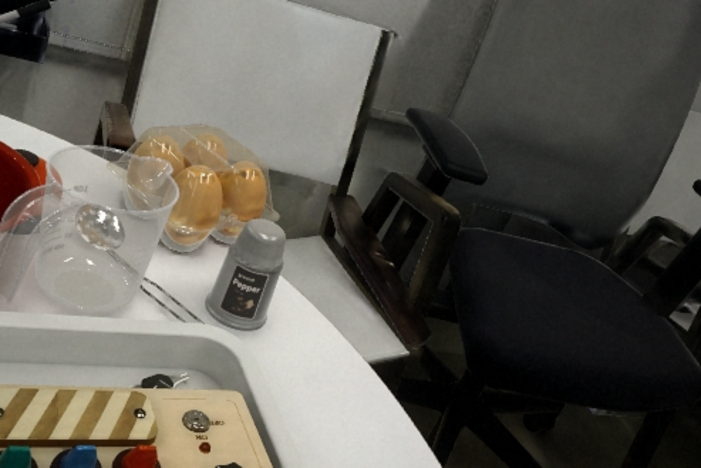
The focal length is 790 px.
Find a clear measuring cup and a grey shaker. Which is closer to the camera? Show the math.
Clear measuring cup: at (76, 228), depth ≈ 45.7 cm
Grey shaker: at (250, 279), depth ≈ 52.0 cm
Compare the depths: 45.7 < 52.0
Closer to the camera: clear measuring cup
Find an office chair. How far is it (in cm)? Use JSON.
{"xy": [585, 168], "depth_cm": 153.2}
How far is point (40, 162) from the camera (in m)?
0.571
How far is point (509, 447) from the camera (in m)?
1.541
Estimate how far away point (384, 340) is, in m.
1.155
